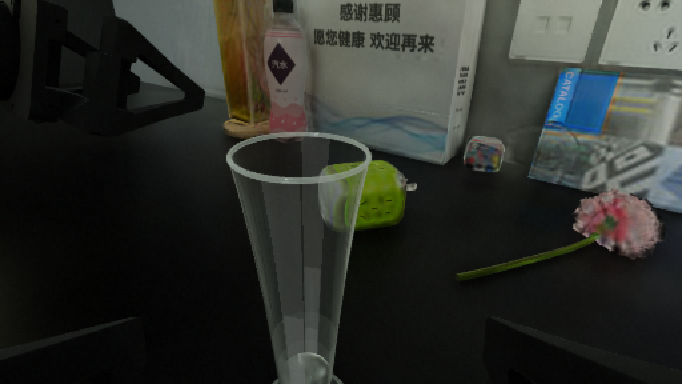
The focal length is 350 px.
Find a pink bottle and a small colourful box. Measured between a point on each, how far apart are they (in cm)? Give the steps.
Pink bottle: pixel (284, 58), depth ≈ 50.5 cm
Small colourful box: pixel (488, 154), depth ≈ 46.9 cm
Difference in the image plane ≈ 31.8 cm
Depth difference = 50.5 - 46.9 = 3.6 cm
Total distance = √(difference in the image plane² + depth difference²) = √(31.8² + 3.6²) = 32.0 cm
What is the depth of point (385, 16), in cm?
45.4
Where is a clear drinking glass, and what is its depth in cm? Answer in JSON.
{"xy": [301, 215], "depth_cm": 10.2}
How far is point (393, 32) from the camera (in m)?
0.457
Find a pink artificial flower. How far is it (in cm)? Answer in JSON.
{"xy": [618, 214], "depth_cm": 30.8}
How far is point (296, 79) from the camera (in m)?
0.526
